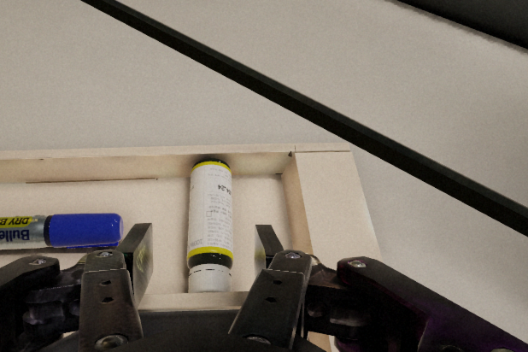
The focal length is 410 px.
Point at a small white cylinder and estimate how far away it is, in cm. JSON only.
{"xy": [206, 236], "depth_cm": 21.0}
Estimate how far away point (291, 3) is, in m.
0.373
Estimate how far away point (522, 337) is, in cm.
20.6
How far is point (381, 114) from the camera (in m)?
0.296
